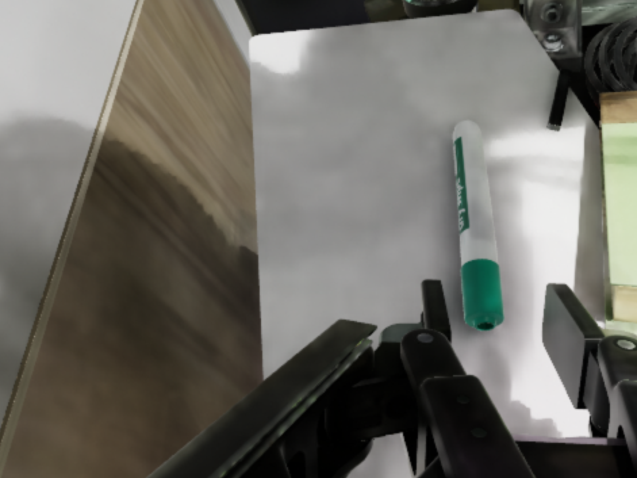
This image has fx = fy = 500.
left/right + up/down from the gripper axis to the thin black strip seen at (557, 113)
right: 59 mm / up: 53 mm
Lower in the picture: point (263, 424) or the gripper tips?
point (263, 424)
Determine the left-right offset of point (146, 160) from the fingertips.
left: 289 mm
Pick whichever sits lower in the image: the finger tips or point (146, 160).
the finger tips
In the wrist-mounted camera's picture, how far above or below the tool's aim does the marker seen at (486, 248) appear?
up: 2 mm
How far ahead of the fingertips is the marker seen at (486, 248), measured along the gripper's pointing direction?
51 mm
